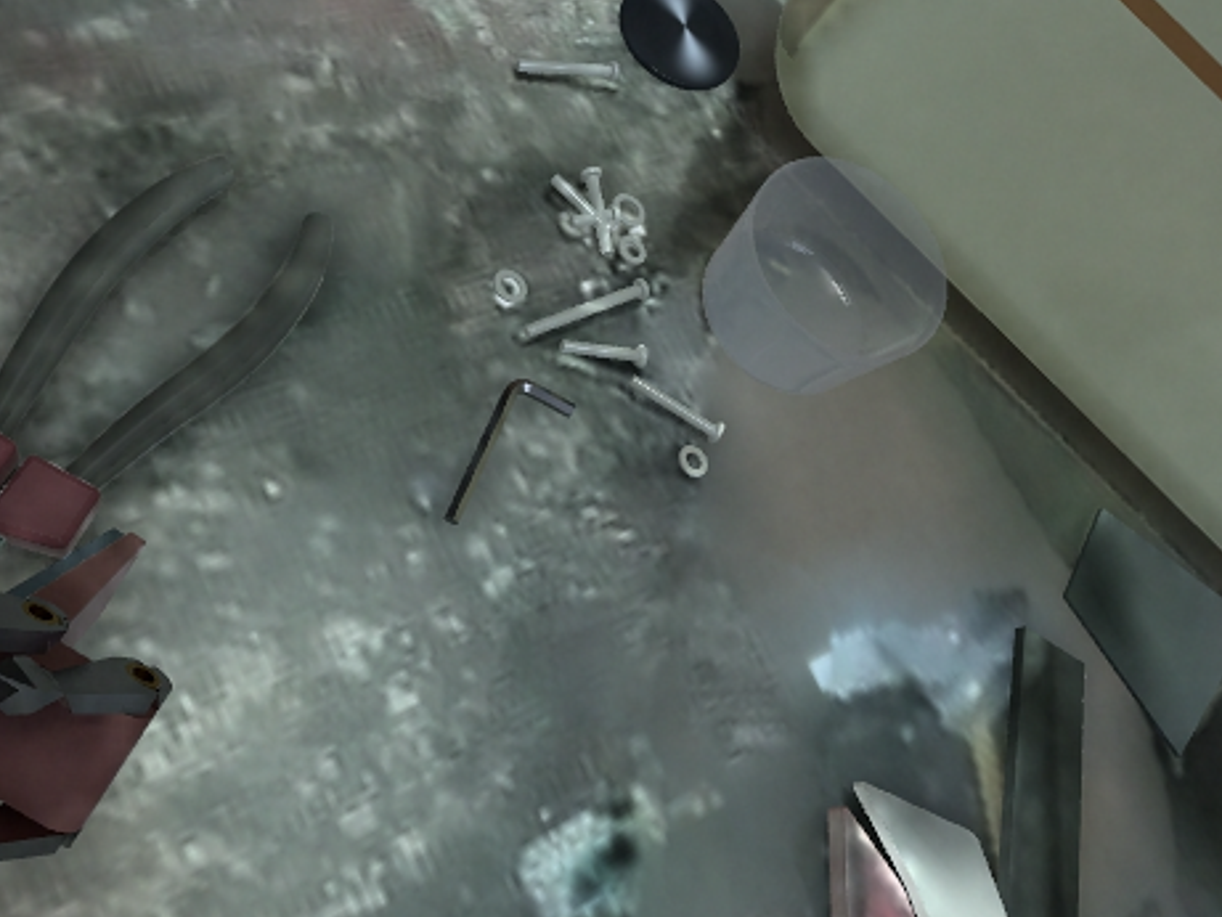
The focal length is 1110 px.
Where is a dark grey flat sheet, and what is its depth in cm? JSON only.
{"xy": [1122, 581], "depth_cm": 37.4}
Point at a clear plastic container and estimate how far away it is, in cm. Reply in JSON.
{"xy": [823, 250], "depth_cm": 37.5}
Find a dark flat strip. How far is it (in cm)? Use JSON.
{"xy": [1056, 735], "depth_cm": 34.1}
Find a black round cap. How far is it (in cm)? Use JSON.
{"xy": [669, 27], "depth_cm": 38.6}
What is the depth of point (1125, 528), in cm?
38.3
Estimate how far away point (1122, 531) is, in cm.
38.2
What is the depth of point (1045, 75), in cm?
30.8
